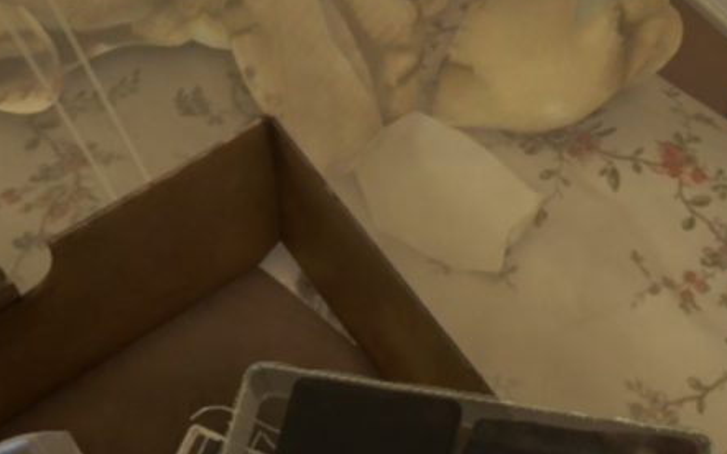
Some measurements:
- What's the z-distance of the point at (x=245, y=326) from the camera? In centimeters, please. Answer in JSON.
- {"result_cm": 42.7}
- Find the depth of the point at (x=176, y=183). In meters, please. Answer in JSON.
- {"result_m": 0.357}
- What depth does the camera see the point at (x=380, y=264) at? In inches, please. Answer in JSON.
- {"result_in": 13.1}
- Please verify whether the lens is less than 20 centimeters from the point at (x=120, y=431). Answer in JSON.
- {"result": false}
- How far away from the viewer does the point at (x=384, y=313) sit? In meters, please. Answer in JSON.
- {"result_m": 0.360}
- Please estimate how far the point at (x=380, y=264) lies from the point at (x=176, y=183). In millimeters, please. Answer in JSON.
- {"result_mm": 87}
